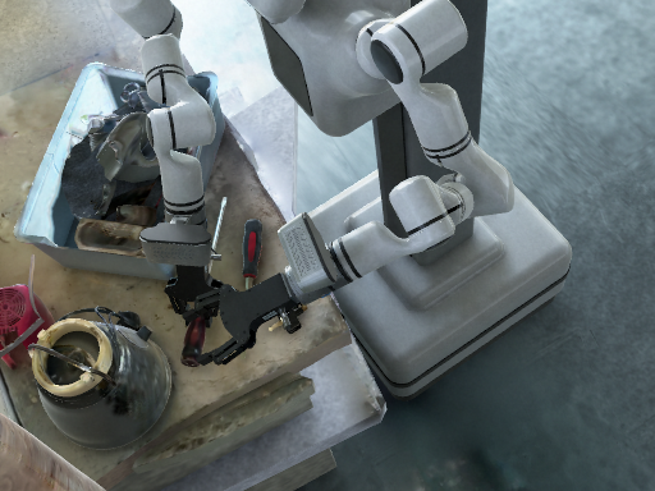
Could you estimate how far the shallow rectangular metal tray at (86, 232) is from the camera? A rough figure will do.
144 cm.
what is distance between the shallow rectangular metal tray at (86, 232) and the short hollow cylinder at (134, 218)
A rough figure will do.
8 cm.
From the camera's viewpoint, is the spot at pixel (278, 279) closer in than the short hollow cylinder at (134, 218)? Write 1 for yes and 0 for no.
1
